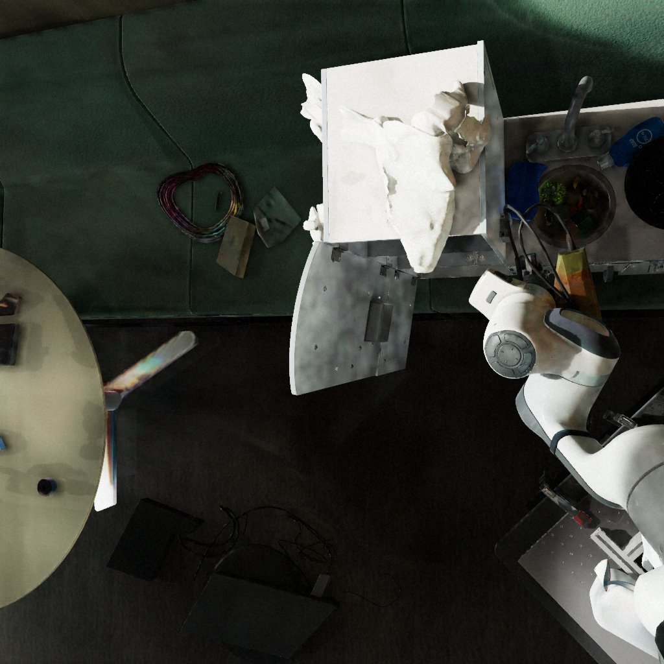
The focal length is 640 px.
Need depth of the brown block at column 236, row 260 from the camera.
Roughly 1.90 meters.

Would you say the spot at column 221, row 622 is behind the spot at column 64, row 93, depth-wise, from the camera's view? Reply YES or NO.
YES

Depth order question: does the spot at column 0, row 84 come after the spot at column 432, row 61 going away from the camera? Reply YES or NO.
YES

